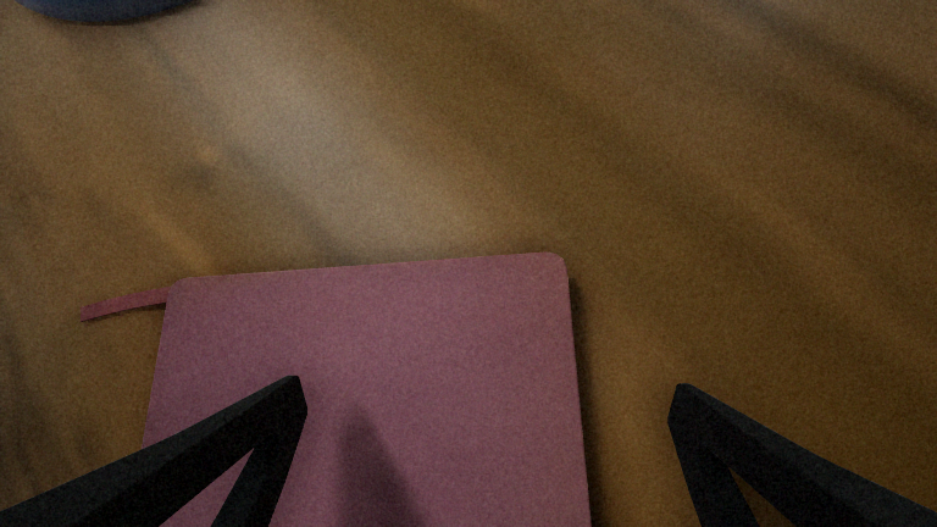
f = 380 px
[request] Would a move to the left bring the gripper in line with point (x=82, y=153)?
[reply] yes
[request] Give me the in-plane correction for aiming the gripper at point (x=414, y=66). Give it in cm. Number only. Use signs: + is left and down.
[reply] [3.3, -8.3]
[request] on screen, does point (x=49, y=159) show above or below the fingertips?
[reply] above
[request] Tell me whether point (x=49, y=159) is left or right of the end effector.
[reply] left
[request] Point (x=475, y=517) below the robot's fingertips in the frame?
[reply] yes
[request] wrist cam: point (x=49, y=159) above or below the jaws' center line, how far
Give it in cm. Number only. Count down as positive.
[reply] -4.4
